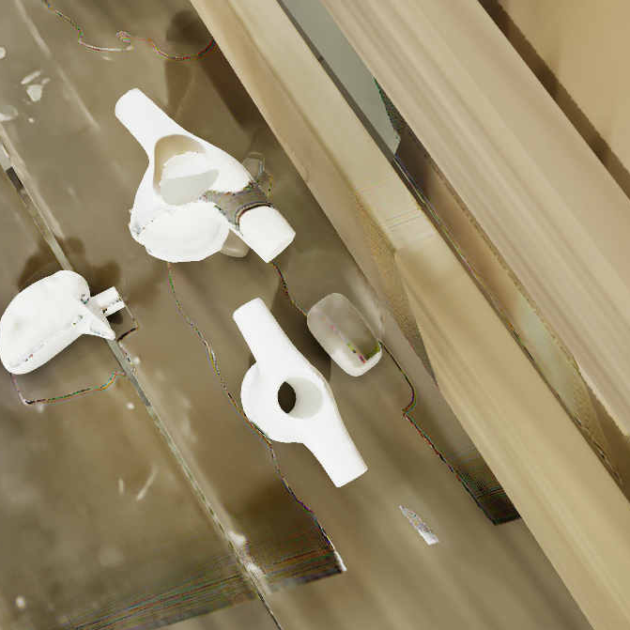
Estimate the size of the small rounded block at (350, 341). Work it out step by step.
Physical size ≈ 6.6 cm
Edges: (318, 302), (371, 367)
Size in the image = sqrt((371 - 318)^2 + (367 - 302)^2) = 84 px
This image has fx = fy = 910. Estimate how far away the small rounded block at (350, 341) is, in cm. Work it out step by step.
Distance = focal length * physical size / size in the image = 910 * 6.6 / 84 = 71.5 cm
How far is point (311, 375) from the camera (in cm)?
58.3
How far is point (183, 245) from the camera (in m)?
0.677
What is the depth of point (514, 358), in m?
0.603
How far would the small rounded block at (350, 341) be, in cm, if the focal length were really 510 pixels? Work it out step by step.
Distance = focal length * physical size / size in the image = 510 * 6.6 / 84 = 40.1 cm
